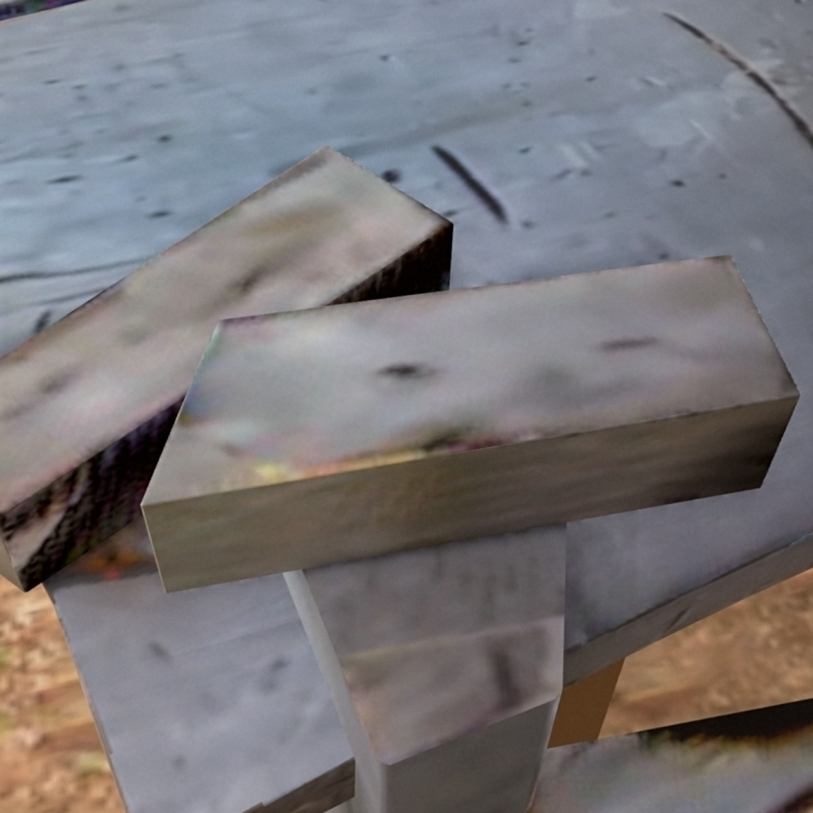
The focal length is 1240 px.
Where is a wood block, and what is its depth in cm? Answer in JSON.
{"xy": [587, 416], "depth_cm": 29.0}
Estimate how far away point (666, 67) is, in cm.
49.8
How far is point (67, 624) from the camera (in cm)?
34.0
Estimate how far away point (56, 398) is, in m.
0.340
